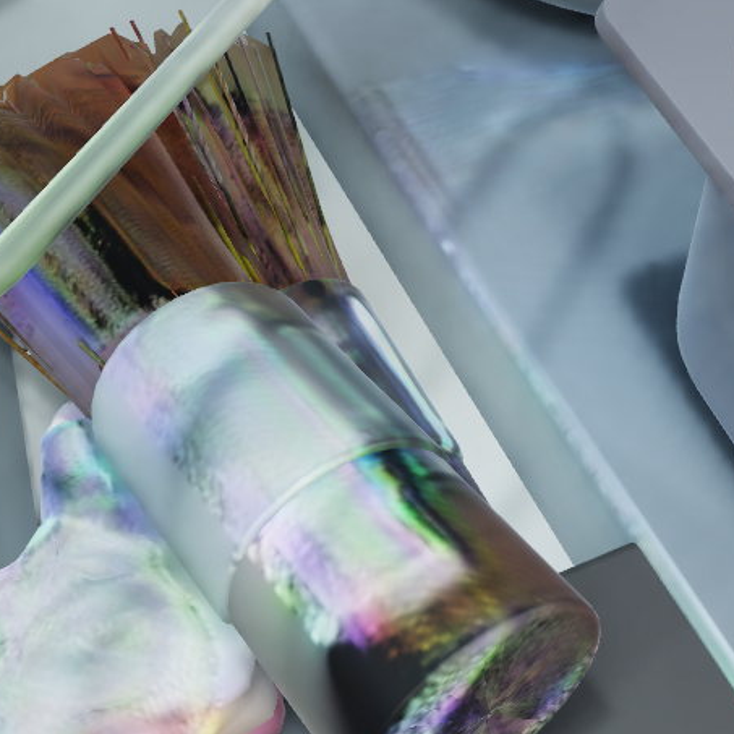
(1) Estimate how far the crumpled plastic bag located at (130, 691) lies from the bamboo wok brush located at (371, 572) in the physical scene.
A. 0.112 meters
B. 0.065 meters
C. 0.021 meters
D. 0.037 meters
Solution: B
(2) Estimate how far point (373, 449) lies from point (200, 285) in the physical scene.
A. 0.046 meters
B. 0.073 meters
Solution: B
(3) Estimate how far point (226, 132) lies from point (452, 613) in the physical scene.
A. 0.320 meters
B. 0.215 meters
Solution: B
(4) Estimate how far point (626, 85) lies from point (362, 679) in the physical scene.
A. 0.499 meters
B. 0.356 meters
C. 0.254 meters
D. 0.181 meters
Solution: C
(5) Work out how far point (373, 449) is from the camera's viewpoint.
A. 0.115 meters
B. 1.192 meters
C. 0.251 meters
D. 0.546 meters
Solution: C
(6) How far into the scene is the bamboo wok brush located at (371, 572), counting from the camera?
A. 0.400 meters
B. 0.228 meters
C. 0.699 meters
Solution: B
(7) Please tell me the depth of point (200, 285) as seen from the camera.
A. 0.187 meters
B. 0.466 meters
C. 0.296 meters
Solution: C
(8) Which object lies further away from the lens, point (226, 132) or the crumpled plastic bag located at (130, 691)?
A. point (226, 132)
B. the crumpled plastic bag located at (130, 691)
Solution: A
